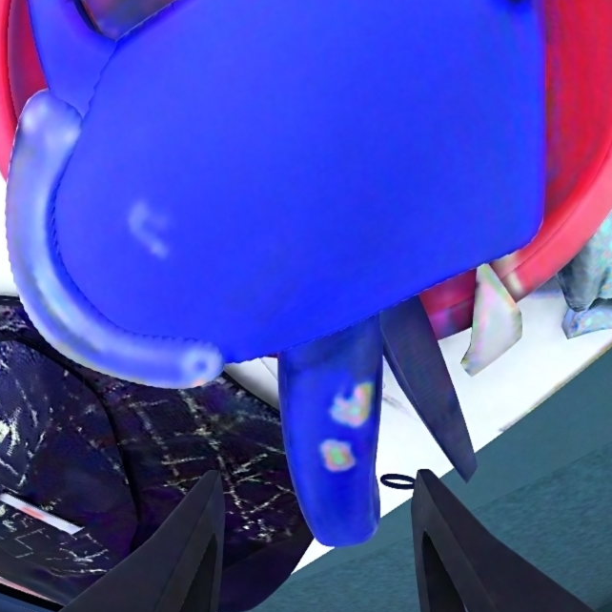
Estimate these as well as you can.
distance from the spot at pixel (136, 183) to the spot at pixel (544, 387) (metres)? Round it. Leave out the unit.
0.23
Could you check if the spot at pixel (498, 186) is closer to the camera than 0.058m? (yes/no)
No
What distance separates the spot at pixel (466, 346) from the camera (metres)? Round it. Leave out the unit.
0.24
Compare the depth of the spot at pixel (92, 250) and the spot at pixel (544, 387); which is closer to the camera?
spot at pixel (92, 250)
Say the depth of the spot at pixel (332, 493). Answer in metres. Round it. Leave out the unit.
0.16
Now find how far the spot at pixel (332, 493) is from the spot at pixel (498, 186). Answer in metres. Round it. Leave out the unit.
0.10
The spot at pixel (268, 334) is less than 0.17m from camera, true? (yes/no)
Yes
